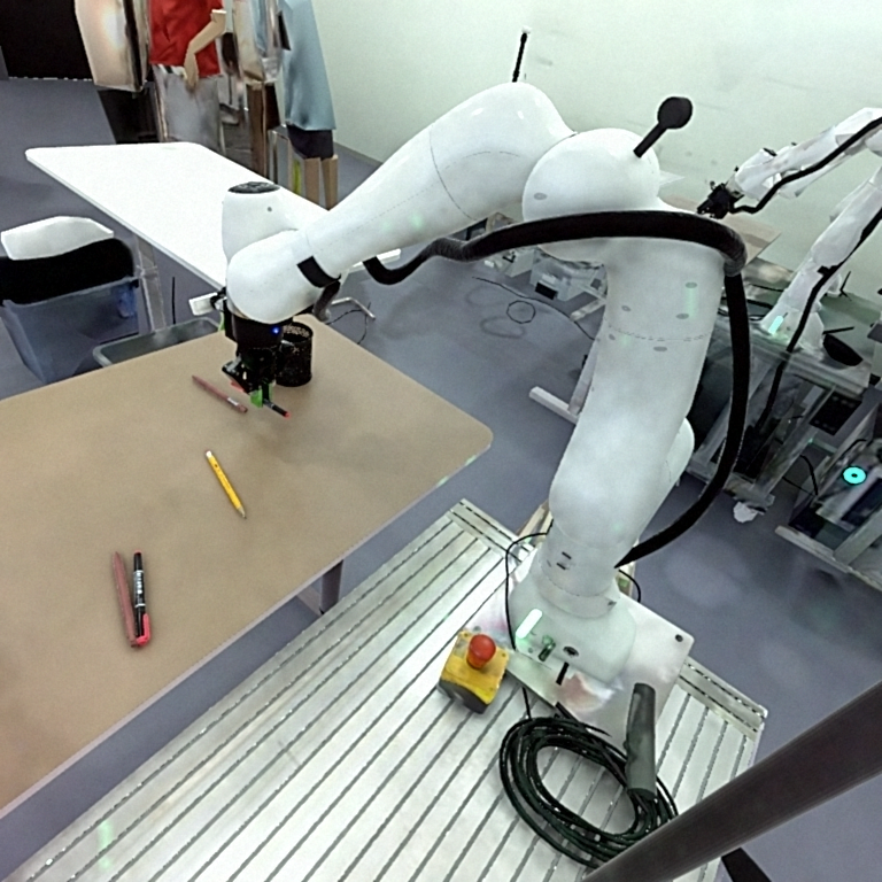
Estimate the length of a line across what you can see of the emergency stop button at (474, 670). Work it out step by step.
Physical size ≈ 7.7 cm
Opposite edges: (448, 658), (499, 682)
Apparent size = sqrt((499 - 448)^2 + (682 - 658)^2) = 56 px
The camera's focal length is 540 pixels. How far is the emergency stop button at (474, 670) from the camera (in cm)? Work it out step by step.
Distance = focal length * physical size / apparent size = 540 * 7.7 / 56 = 74.2 cm
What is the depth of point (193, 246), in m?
1.434
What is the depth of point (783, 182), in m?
1.818
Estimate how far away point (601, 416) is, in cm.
59.4
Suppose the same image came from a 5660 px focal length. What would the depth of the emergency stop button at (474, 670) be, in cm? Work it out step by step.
Distance = focal length * physical size / apparent size = 5660 * 7.7 / 56 = 778.2 cm
